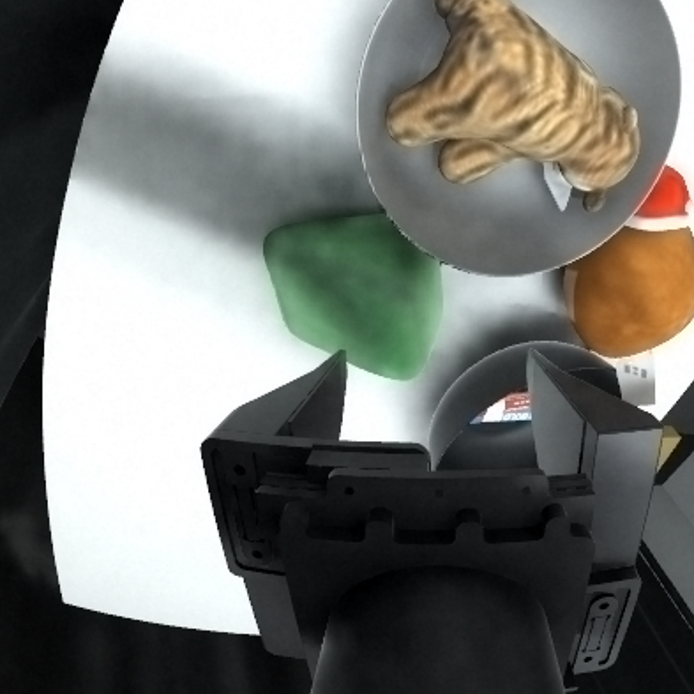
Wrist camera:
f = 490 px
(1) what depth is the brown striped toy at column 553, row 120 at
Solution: 0.168 meters
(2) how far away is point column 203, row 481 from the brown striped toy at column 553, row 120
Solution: 0.378 meters
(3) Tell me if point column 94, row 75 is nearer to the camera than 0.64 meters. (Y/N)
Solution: Y
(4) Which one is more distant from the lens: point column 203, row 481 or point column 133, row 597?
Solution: point column 133, row 597
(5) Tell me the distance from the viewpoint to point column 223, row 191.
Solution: 0.255 meters
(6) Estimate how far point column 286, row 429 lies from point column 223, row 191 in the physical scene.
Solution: 0.168 meters
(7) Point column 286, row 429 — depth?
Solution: 0.137 meters
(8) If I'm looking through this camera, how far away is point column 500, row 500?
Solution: 0.104 meters
